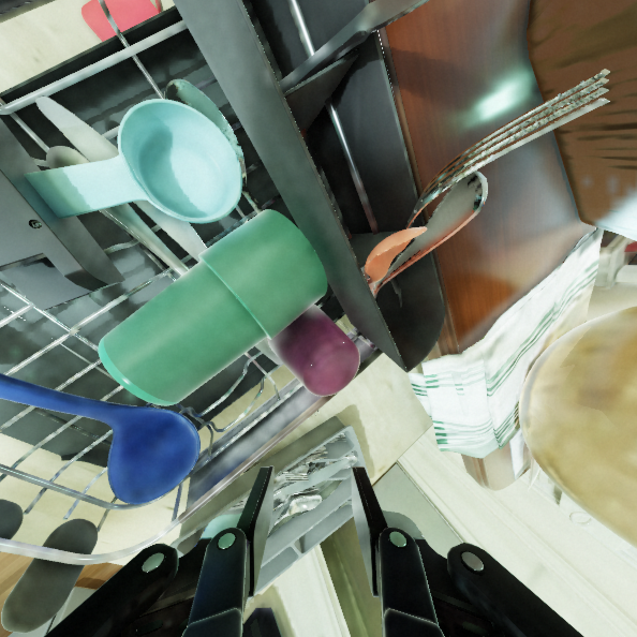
Question: Identify the one closer to the camera: the green cup at (201, 338) or the fork at (446, 178). Format: JSON
Answer: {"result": "fork"}

Question: How far off is the point at (630, 419) from whoever took this picture? [cm] Format: JSON
Answer: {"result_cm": 18.5}

Question: So which is further, the striped towel at (498, 373) or the point at (163, 334)? Format: JSON
Answer: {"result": "striped towel at (498, 373)"}

Question: Ranking the point at (565, 29) and the blue utensil at (168, 458) by distance from the camera, which comes out farther? Format: JSON
Answer: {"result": "blue utensil at (168, 458)"}

Question: Let me know the depth of the point at (314, 210). [cm] Format: JSON
Answer: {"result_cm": 13.2}

Question: Depth to the point at (225, 290), please. [cm] Format: JSON
Answer: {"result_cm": 12.5}

Question: Work out how far the point at (290, 119) is from the camera's viewpoint. [cm] Format: JSON
Answer: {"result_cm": 9.0}

